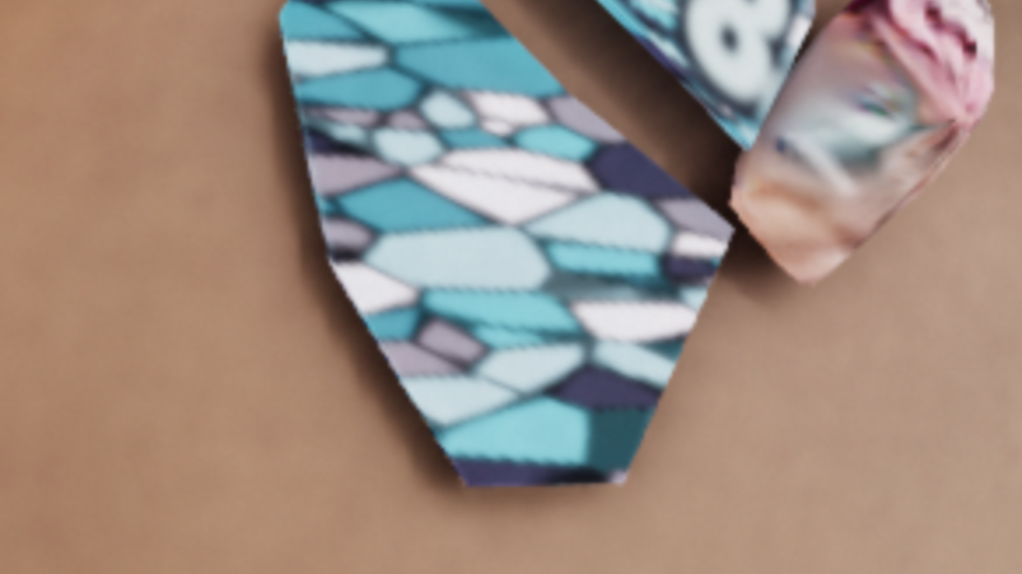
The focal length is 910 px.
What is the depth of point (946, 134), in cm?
20.6
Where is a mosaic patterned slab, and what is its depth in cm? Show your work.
Pixel: (516, 239)
Opposite edges: (287, 67), (656, 408)
Apparent size = sqrt((656 - 287)^2 + (408 - 67)^2) = 502 px
Physical size: about 11.3 cm
Depth = focal length * physical size / apparent size = 910 * 11.3 / 502 = 20.5 cm
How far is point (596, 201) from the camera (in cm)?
20.3
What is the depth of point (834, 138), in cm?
20.0
